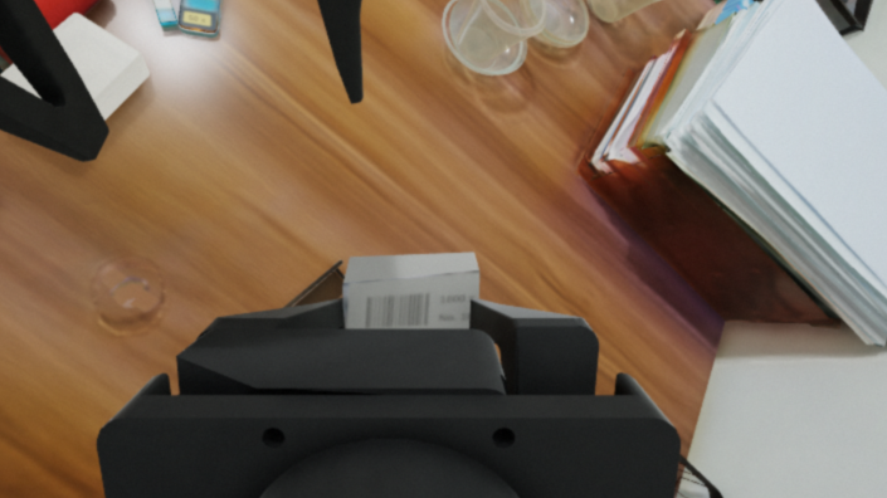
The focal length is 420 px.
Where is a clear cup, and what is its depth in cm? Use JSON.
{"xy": [518, 10], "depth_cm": 51.6}
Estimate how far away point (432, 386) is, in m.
0.080
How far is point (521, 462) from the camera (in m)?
0.074
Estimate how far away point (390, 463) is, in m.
0.068
